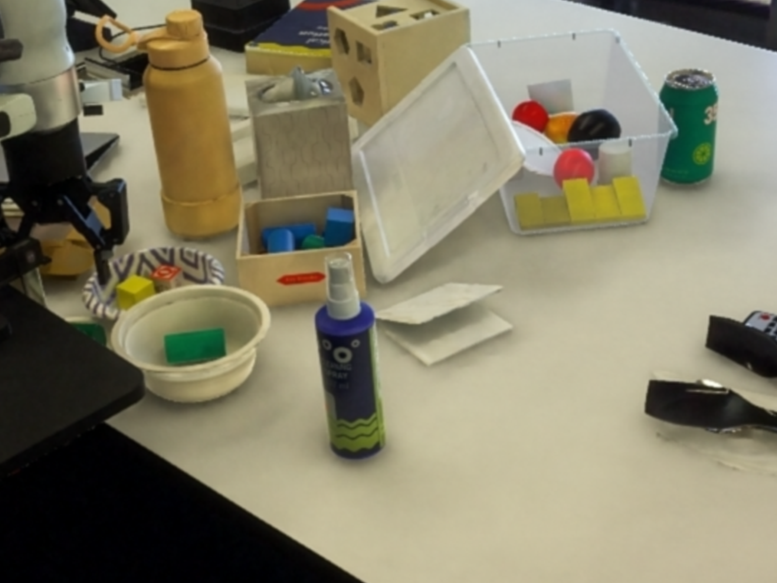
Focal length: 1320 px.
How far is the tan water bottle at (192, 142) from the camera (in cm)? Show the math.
Physical size ≈ 20.3 cm
Opposite edges: (180, 67), (208, 237)
Size in pixels = sqrt((208 - 180)^2 + (237 - 67)^2) = 172 px
Distance from the camera = focal length * physical size / size in pixels = 1320 * 20.3 / 172 = 155.8 cm
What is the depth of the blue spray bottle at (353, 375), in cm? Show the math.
Physical size ≈ 4.9 cm
Opposite edges: (322, 378), (379, 373)
Size in pixels = sqrt((379 - 322)^2 + (378 - 373)^2) = 57 px
Distance from the camera = focal length * physical size / size in pixels = 1320 * 4.9 / 57 = 113.5 cm
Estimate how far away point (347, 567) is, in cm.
105.1
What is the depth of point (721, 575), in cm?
99.8
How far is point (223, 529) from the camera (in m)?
2.249
